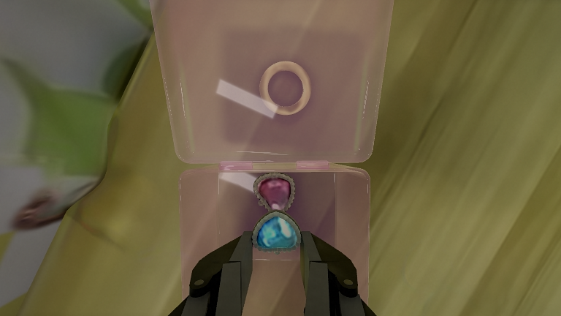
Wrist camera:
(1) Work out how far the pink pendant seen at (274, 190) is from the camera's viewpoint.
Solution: approx. 13.6cm
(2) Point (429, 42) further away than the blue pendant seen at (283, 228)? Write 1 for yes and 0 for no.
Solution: 1
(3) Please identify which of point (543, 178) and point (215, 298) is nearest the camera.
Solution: point (215, 298)
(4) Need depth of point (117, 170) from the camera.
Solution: approx. 14.6cm
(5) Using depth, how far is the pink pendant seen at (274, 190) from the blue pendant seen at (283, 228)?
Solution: approx. 2.9cm
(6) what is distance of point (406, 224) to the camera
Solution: approx. 14.9cm
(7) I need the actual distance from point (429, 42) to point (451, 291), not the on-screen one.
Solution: approx. 20.1cm
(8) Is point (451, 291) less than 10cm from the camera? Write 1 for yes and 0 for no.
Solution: 0
